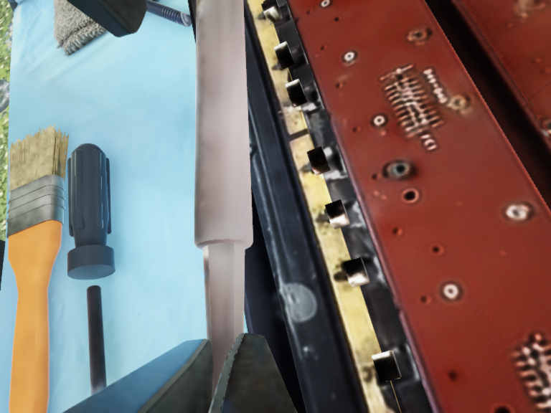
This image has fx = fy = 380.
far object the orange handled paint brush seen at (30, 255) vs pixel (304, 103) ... the orange handled paint brush seen at (30, 255)
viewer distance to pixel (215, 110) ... 8.5 centimeters
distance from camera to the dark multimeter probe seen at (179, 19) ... 23.4 centimeters
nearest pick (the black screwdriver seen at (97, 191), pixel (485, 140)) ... pixel (485, 140)
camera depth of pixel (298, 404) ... 14.1 centimeters
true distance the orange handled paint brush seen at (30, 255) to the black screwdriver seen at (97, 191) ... 5.1 centimeters
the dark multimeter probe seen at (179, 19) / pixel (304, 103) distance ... 12.1 centimeters
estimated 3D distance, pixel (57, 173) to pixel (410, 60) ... 19.7 centimeters
